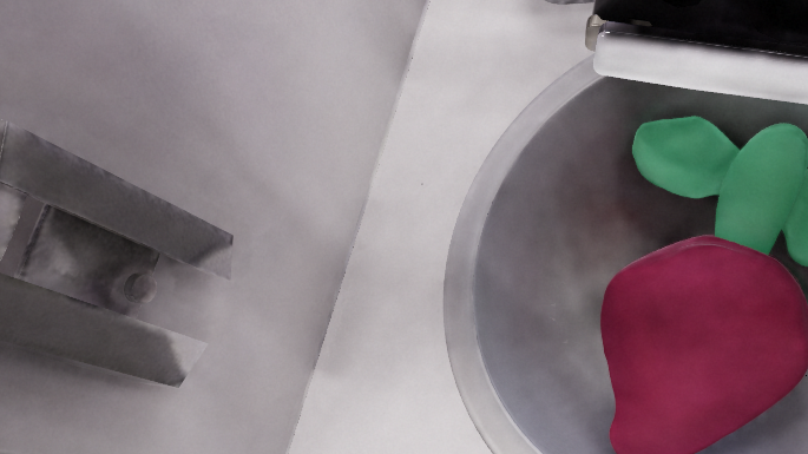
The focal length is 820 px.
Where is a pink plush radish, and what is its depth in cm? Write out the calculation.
Pixel: (692, 349)
Opposite edges: (713, 445), (776, 122)
Size in pixels = sqrt((776 - 713)^2 + (445 - 122)^2) = 329 px
Real size ≈ 10.1 cm
Depth = focal length * real size / size in pixels = 820 * 10.1 / 329 = 25.2 cm
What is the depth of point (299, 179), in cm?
27.6
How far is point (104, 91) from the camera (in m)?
0.213
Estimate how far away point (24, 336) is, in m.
0.187
